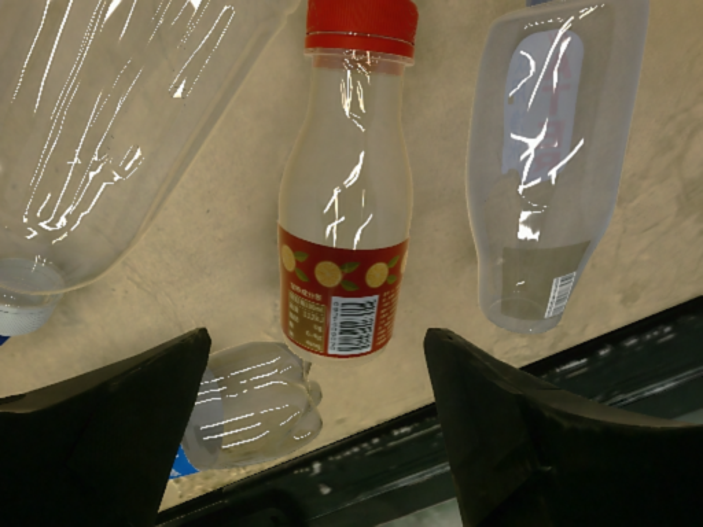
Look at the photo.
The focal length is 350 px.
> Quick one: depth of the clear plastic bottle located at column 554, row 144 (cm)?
13.0 centimeters
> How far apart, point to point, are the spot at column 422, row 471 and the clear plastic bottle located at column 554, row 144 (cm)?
28.1 centimeters
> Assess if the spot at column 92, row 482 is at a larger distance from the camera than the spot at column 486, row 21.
no
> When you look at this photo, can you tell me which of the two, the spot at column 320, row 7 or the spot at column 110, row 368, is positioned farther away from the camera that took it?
the spot at column 320, row 7
